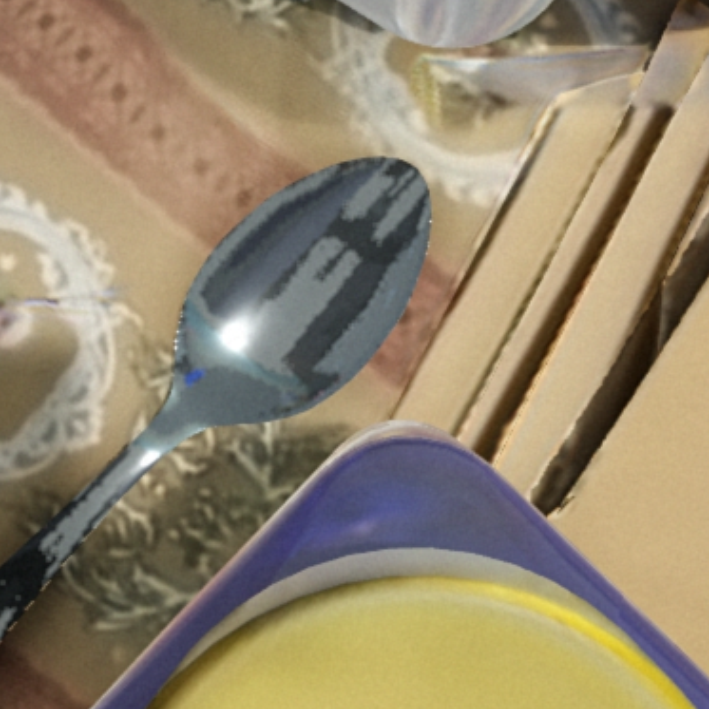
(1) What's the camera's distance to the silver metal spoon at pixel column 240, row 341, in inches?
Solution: 8.6 inches
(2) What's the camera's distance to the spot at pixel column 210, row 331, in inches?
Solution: 8.5 inches
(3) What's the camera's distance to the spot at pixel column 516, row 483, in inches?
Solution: 8.2 inches
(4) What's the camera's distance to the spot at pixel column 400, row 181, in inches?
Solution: 8.1 inches
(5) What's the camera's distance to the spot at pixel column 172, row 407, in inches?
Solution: 8.3 inches
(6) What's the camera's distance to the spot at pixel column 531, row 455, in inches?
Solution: 8.2 inches
